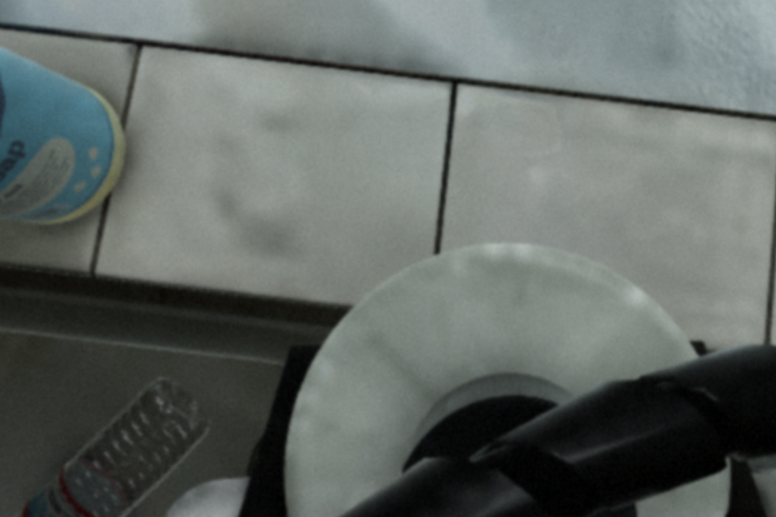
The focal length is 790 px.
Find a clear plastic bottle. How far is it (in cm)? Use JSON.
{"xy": [153, 415], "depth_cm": 61.8}
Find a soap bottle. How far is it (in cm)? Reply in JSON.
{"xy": [21, 124], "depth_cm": 27.9}
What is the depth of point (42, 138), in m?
0.293
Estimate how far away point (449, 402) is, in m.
0.096
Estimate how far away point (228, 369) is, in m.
0.682
